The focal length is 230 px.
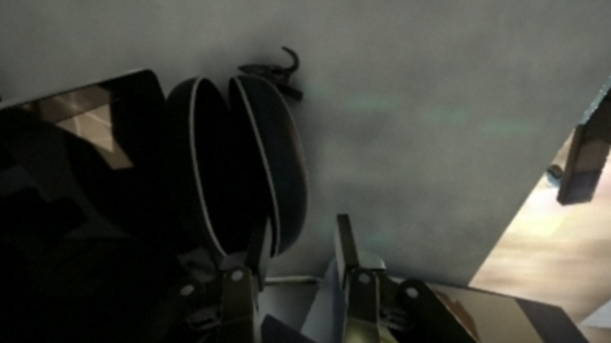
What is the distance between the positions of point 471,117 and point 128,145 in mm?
211

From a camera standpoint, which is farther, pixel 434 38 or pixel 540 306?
pixel 540 306

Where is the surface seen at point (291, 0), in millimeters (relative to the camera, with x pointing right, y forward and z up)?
(-8, 138, 98)

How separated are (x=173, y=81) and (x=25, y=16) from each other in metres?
0.10

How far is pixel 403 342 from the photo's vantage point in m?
0.10

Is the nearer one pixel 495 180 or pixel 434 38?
pixel 434 38

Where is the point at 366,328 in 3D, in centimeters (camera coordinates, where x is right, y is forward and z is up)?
(2.0, 7.6, -5.3)

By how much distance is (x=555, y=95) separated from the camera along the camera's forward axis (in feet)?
0.47

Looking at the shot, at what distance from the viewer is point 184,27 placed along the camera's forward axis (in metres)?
0.15

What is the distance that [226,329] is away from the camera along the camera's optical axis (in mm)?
75

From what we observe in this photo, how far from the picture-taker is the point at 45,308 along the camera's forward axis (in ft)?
0.30

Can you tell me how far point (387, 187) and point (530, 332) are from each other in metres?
0.21

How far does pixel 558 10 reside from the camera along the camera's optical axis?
12.3cm

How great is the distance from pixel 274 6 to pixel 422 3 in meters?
0.08

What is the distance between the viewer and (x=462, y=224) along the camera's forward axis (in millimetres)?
210

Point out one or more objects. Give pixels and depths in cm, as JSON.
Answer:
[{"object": "black case", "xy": [215, 173], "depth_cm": 19.2}]

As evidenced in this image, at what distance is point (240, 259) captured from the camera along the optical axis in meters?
0.11

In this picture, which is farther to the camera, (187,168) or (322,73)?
(322,73)
